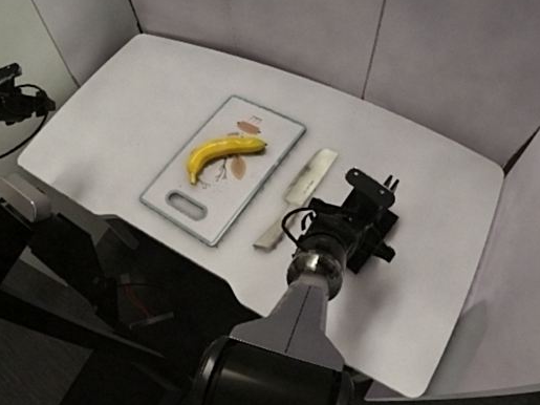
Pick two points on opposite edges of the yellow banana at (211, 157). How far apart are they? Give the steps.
Physical span ~ 15.4 cm
Edge pixels: (187, 170), (250, 137)
Apparent span = sqrt((250 - 187)**2 + (170 - 137)**2) = 71 px
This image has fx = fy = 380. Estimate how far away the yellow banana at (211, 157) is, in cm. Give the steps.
Depth = focal length * physical span / apparent span = 380 * 15.4 / 71 = 82.4 cm
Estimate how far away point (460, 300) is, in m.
0.674
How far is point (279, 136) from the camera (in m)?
0.849
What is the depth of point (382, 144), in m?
0.825
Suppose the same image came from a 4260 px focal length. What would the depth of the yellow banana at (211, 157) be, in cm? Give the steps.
Depth = focal length * physical span / apparent span = 4260 * 15.4 / 71 = 924.0 cm
